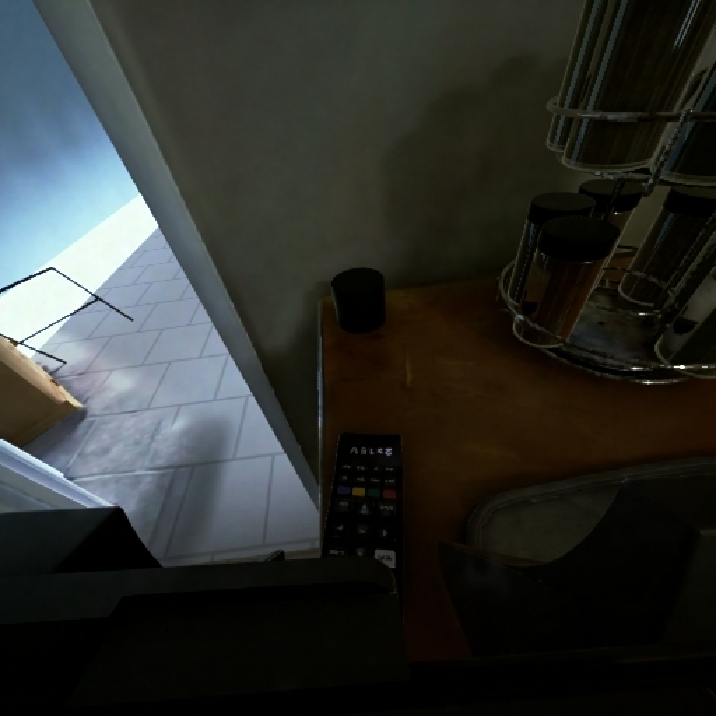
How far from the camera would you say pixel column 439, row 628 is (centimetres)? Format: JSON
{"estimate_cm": 15.1}
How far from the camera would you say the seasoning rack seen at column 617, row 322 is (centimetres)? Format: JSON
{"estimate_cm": 27.3}
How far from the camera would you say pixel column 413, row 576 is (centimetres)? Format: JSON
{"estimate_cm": 16.7}
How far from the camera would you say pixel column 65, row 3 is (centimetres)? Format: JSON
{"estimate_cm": 21.7}
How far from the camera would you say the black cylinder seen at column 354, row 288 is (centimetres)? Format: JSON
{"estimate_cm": 29.7}
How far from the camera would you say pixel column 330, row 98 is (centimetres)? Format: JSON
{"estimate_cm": 26.9}
